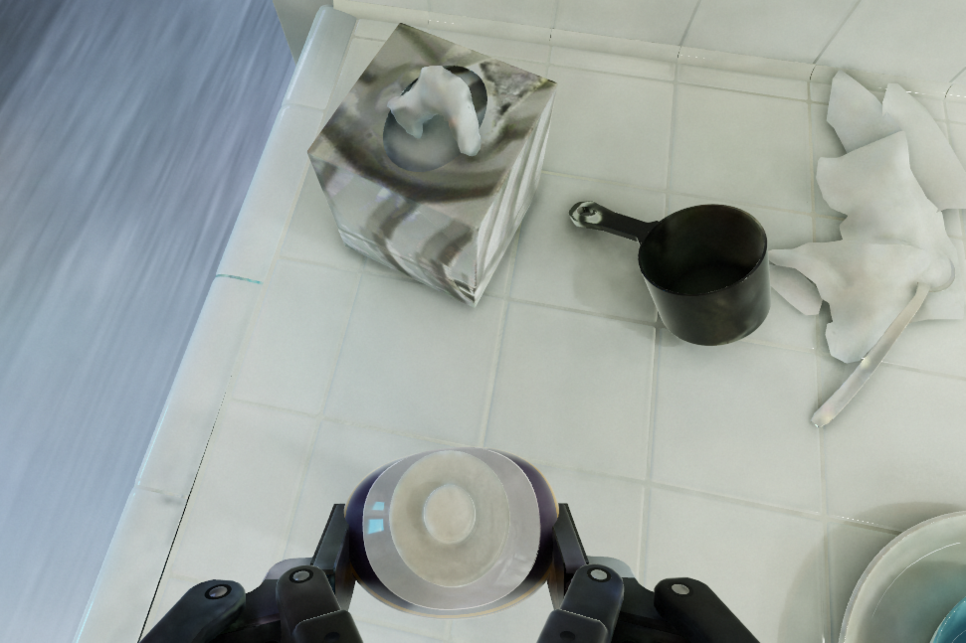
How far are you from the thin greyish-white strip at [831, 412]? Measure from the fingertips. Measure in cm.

That's about 33.2 cm.

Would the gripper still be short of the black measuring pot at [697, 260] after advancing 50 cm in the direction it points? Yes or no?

no

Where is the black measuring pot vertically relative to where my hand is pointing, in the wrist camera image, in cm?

Should be 6.0 cm up.

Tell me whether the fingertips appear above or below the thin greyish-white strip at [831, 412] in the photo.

In the photo, the fingertips are below the thin greyish-white strip at [831, 412].

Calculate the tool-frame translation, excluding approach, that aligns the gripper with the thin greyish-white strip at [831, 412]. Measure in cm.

Go 25.2 cm right and 3.7 cm down.

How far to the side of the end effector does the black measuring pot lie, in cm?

Something like 17.8 cm right.

